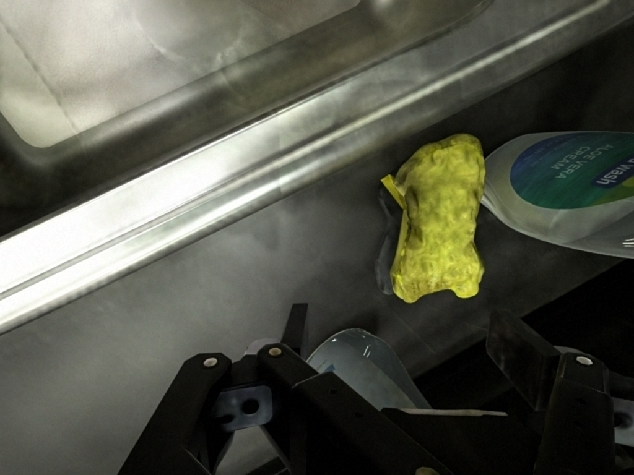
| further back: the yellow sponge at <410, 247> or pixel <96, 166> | pixel <96, 166> |
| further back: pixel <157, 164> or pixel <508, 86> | pixel <508, 86> |
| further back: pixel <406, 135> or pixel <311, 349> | pixel <311, 349> |
